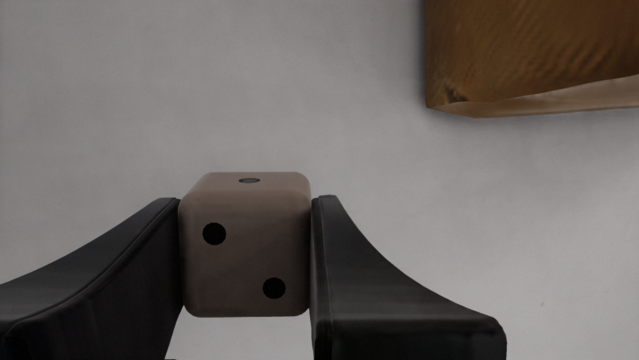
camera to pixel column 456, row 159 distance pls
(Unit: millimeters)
273 mm
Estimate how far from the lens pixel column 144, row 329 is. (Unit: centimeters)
10.2 cm
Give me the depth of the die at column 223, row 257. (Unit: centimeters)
11.9 cm
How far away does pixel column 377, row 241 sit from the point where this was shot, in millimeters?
264 mm
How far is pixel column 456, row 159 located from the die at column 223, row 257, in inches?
7.1 in
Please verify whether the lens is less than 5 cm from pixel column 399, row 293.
no
